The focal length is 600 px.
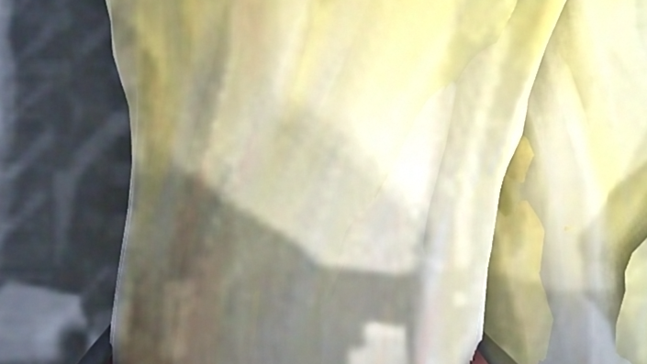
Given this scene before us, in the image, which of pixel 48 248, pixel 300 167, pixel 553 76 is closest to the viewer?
pixel 300 167

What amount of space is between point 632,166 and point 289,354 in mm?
99

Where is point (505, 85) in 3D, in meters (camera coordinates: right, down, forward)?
(0.033, -0.018, 0.113)

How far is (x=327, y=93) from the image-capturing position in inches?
3.88

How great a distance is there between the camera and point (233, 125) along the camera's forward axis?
3.99 inches

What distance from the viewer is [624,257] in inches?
6.05

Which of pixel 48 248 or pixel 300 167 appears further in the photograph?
pixel 48 248

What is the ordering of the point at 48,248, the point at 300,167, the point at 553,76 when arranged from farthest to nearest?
1. the point at 48,248
2. the point at 553,76
3. the point at 300,167

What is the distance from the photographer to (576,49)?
0.144 meters

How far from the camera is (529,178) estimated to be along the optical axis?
0.153 meters

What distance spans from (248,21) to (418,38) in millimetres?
29

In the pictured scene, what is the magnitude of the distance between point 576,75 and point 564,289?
0.173ft

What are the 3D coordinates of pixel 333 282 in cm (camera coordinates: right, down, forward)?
(0.2, 1.7, 10.0)

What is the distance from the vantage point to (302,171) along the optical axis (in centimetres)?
9.9

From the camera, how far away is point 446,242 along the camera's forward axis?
0.362 feet

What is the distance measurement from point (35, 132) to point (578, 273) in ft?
0.500

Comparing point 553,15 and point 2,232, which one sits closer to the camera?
point 553,15

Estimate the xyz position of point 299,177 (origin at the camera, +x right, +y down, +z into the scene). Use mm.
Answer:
(-4, -1, 99)

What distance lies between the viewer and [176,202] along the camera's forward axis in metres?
0.103

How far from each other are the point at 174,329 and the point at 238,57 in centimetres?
4.8

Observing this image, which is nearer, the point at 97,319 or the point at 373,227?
the point at 373,227

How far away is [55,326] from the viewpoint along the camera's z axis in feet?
0.551

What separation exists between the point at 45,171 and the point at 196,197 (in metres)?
0.090
